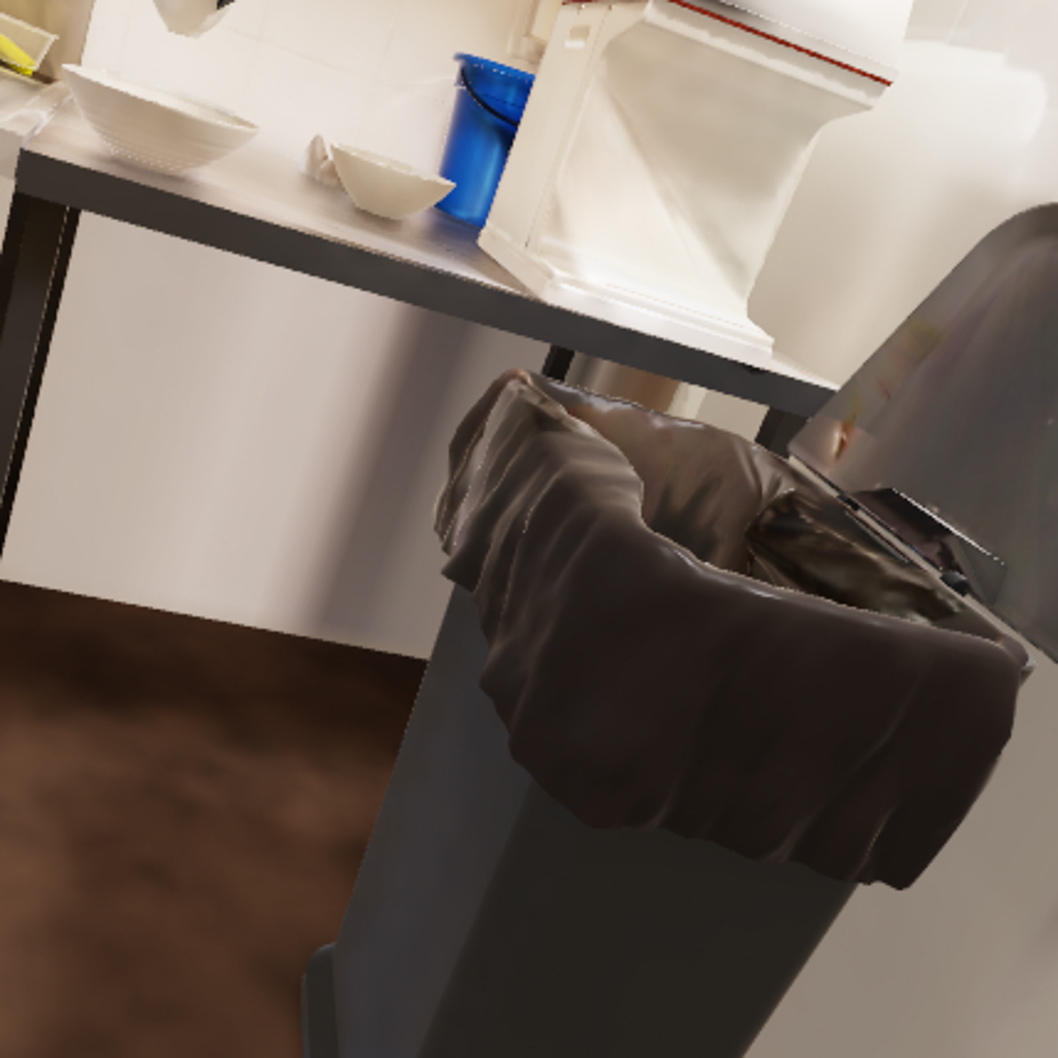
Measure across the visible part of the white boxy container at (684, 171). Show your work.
Real size ≈ 33.8 cm
Edges: (545, 53), (801, 159)
Apparent size = sqrt((801 - 545)^2 + (159 - 53)^2) = 277 px
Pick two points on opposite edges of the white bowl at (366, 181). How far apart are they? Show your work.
Real size ≈ 13.5 cm
Edges: (338, 171), (436, 204)
Apparent size = sqrt((436 - 338)^2 + (204 - 171)^2) = 103 px
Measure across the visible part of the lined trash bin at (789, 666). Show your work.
Real size ≈ 45.8 cm
Edges: (446, 564), (1010, 733)
Apparent size = sqrt((1010 - 446)^2 + (733 - 564)^2) = 589 px
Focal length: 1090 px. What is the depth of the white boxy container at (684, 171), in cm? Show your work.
Distance = focal length * real size / apparent size = 1090 * 33.8 / 277 = 133.0 cm
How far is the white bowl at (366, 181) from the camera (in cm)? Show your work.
Distance = focal length * real size / apparent size = 1090 * 13.5 / 103 = 142.9 cm
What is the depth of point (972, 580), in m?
0.946
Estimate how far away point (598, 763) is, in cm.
74.6
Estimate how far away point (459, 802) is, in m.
1.006
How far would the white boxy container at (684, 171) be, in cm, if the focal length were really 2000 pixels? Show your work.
Distance = focal length * real size / apparent size = 2000 * 33.8 / 277 = 244.0 cm
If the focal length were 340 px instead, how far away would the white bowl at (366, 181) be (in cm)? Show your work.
Distance = focal length * real size / apparent size = 340 * 13.5 / 103 = 44.6 cm
